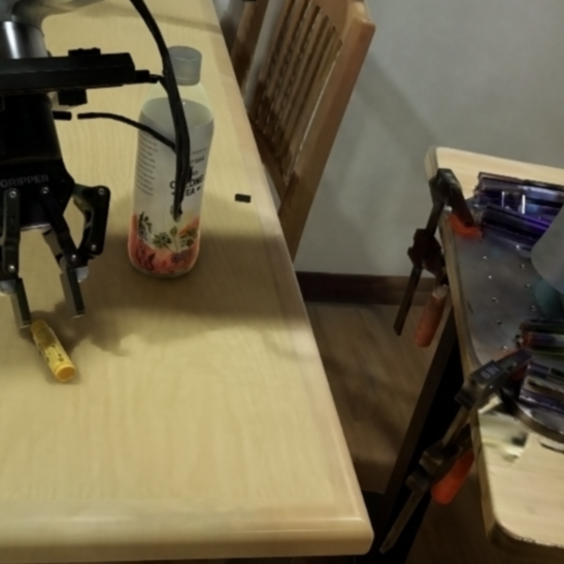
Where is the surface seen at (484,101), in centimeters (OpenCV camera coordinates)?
(45.9, -41.0, 194.4)

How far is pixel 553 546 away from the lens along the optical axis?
0.63 m

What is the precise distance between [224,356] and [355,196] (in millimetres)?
1353

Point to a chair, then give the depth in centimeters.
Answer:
(300, 188), 137.8 centimeters

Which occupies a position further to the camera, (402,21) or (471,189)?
(402,21)

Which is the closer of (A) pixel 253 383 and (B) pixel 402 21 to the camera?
(A) pixel 253 383

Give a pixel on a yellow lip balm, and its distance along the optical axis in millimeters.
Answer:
(44, 333), 679 millimeters

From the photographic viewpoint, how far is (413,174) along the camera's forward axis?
2024mm

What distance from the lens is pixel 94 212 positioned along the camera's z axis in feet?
2.26

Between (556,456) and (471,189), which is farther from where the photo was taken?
(471,189)

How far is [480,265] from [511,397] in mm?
216

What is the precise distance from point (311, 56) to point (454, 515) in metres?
0.90

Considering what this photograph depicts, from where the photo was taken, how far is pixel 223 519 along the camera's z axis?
22.76 inches

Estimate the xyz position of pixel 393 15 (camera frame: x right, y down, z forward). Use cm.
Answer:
(23.2, -55.5, 178.4)

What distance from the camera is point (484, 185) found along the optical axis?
3.389ft

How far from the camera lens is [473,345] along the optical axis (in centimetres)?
80.5

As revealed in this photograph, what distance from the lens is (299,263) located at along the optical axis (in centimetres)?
211.3

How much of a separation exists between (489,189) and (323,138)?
368 mm

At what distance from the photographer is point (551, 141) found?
80.43 inches
